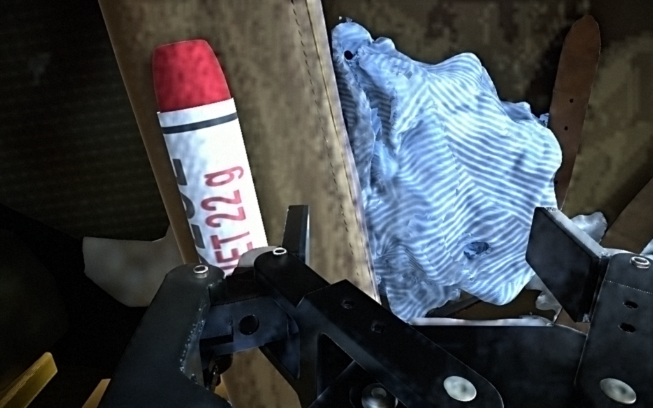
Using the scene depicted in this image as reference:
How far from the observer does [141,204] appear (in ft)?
3.202

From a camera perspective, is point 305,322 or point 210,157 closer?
point 305,322

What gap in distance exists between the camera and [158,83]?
0.197 m

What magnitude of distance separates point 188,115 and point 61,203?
93.6 centimetres

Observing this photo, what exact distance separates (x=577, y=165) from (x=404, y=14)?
0.768 feet

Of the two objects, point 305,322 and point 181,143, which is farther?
point 181,143

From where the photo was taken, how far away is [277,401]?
282mm

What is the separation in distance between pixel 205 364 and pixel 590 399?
3.14 inches

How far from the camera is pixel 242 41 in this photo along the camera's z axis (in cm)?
21.7

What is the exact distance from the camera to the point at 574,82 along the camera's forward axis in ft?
1.372

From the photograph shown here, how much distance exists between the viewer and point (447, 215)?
0.405m

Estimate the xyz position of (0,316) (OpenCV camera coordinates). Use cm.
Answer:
(-63.6, 22.0, 89.1)

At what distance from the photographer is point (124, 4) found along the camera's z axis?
21.3 centimetres

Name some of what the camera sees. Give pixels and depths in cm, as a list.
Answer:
- glue stick [221,183]: 20.6 cm

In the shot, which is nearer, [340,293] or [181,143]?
[340,293]

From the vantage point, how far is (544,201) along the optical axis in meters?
0.388

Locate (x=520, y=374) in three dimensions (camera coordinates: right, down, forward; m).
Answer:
(0.036, 0.031, 0.084)

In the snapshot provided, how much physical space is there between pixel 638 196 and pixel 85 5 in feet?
3.064
